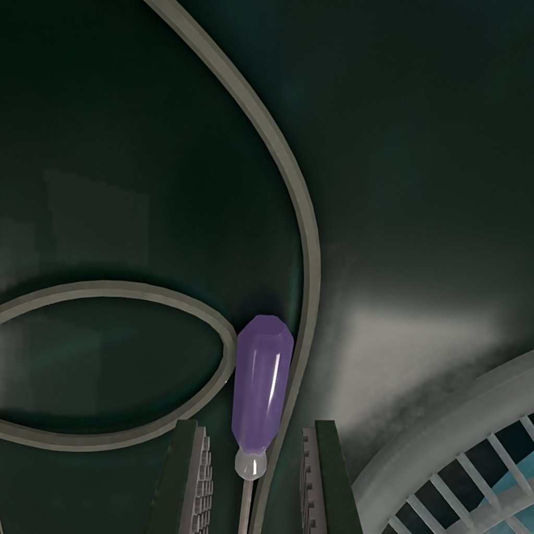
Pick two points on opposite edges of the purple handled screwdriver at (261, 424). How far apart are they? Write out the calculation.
Actual size ≈ 1.5 cm
Endpoints: (232, 422), (279, 426)
Apparent size = √((279 - 232)² + (426 - 422)²) = 47 px
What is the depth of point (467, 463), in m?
0.141
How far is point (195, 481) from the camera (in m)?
0.105
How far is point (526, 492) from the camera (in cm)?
13.4
